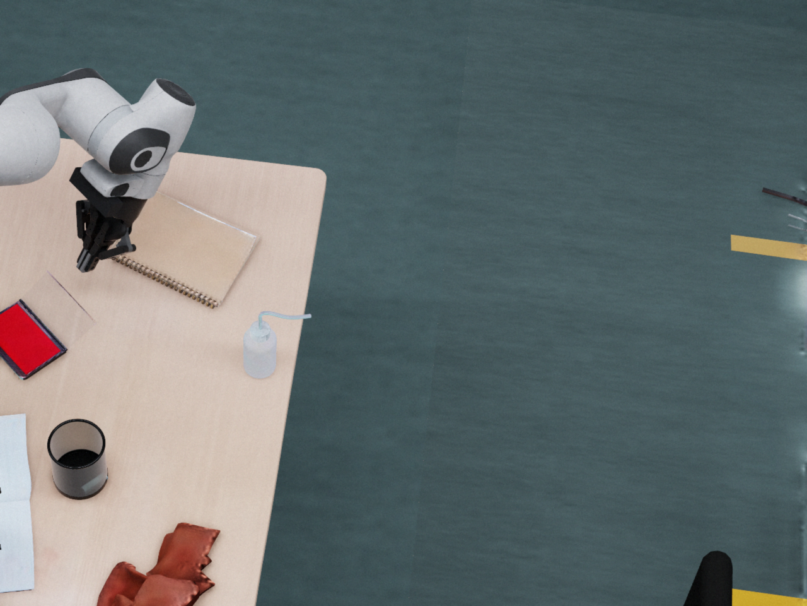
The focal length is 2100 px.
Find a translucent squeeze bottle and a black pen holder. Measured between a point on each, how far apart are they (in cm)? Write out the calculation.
Translucent squeeze bottle: pixel (265, 358), depth ≈ 326.2 cm
Black pen holder: pixel (87, 462), depth ≈ 320.8 cm
Gap across the image ≈ 31.2 cm
Depth gap = 326.2 - 320.8 = 5.4 cm
Total distance = √(gap across the image² + depth gap²) = √(31.2² + 5.4²) = 31.7 cm
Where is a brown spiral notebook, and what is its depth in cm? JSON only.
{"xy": [193, 240], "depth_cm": 343.7}
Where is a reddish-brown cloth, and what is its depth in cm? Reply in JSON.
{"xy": [176, 577], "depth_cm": 308.7}
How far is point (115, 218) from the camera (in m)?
3.226
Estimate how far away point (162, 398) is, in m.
3.282
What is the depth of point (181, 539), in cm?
312.7
